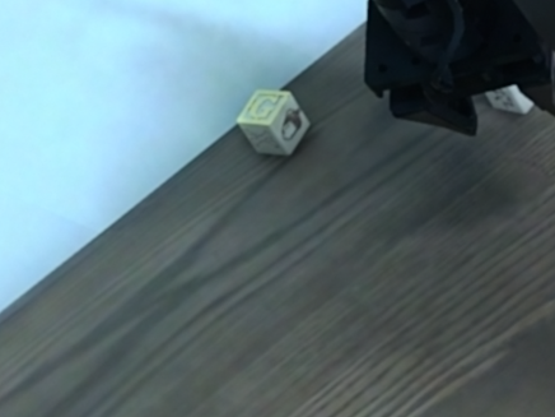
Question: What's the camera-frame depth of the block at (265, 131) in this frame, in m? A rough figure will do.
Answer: The range from the camera to the block at (265, 131) is 2.1 meters.

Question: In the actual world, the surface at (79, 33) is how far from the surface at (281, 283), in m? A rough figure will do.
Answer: The distance separating the surface at (79, 33) and the surface at (281, 283) is roughly 0.2 meters.

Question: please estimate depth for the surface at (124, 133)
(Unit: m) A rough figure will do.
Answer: Judging by eye, the surface at (124, 133) is 2.1 meters from the camera.

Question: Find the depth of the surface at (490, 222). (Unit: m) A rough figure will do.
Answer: The depth at the surface at (490, 222) is 1.9 meters.

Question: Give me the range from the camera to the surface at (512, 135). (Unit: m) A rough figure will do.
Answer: The camera sees the surface at (512, 135) at a depth of 2.0 meters.

